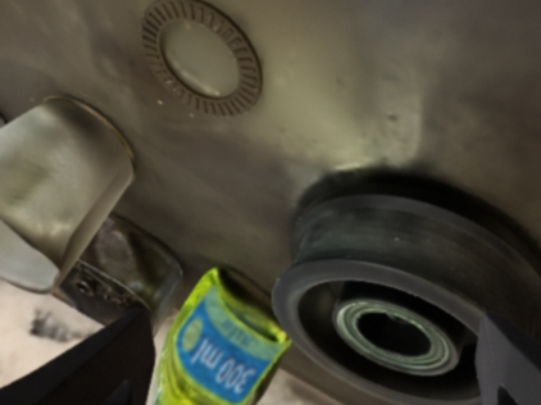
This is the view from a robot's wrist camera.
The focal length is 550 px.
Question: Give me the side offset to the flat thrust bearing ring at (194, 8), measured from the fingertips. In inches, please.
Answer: 2.2 inches to the left, more or less.

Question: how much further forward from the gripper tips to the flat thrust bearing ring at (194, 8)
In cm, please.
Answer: About 15.6 centimetres, forward only.

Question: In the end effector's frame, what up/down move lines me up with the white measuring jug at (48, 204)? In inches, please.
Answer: The gripper's vertical error to the white measuring jug at (48, 204), expressed in its own frame, is 2.2 inches down.

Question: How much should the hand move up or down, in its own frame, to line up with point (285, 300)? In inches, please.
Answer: For the arm to point straight at point (285, 300), its up/down shift in gripper coordinates is 4.0 inches down.

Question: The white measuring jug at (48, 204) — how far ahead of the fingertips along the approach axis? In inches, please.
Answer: 6.2 inches along the approach axis.

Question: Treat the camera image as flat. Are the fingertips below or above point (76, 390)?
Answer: In the camera image, the fingertips are above point (76, 390).

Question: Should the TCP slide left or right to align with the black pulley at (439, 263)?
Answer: Right, as far as I can tell.

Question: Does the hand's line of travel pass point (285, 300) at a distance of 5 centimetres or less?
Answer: No

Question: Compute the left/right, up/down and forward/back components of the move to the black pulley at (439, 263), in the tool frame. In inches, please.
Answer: Shift 2.0 inches to the right, 2.2 inches down and 4.2 inches forward.

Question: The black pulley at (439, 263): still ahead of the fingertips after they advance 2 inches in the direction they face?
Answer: Yes

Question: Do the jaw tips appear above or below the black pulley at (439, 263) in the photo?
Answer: In the photo, the jaw tips are below the black pulley at (439, 263).

